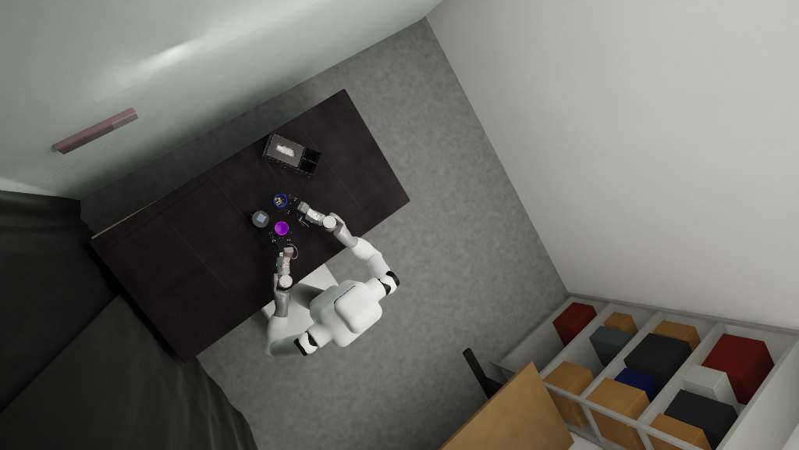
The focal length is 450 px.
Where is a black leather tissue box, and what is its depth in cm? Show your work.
Position in the image: (309, 164)
Endpoints: (266, 144), (317, 165)
Span in the image = sqrt((317 - 266)^2 + (165 - 144)^2) = 55 px
Actual span: about 27.1 cm
Distance = focal length * actual span / span in the image = 450 * 27.1 / 55 = 221.7 cm
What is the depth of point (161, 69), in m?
1.357
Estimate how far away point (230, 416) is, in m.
2.537
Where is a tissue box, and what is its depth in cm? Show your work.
Position in the image: (297, 156)
Endpoints: (270, 144), (301, 156)
Span in the image = sqrt((301 - 270)^2 + (156 - 144)^2) = 33 px
Actual span: about 16.0 cm
Distance = focal length * actual span / span in the image = 450 * 16.0 / 33 = 218.2 cm
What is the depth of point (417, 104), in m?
3.522
